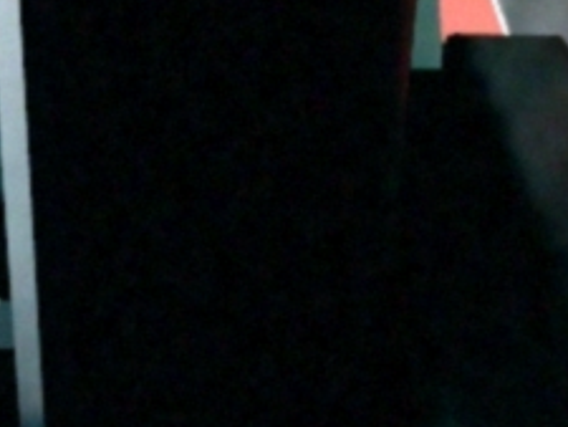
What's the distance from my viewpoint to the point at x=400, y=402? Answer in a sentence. From the lens, the point at x=400, y=402 is about 0.05m away.
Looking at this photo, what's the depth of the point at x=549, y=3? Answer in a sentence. The point at x=549, y=3 is at a depth of 0.27m.
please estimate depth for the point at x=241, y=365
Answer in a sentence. The distance between the camera and the point at x=241, y=365 comes out to 0.04m.
